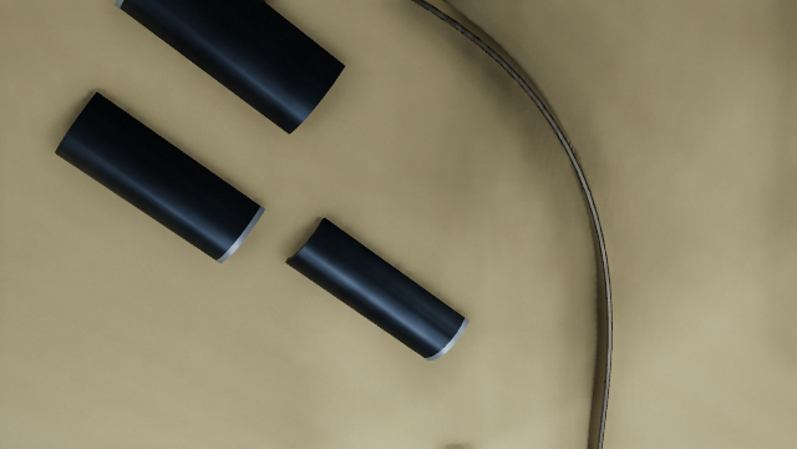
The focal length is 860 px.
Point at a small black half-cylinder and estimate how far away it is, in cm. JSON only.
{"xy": [350, 283], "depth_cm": 11.0}
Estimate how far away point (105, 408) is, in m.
0.123
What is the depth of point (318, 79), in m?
0.097
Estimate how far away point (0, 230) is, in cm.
11.0
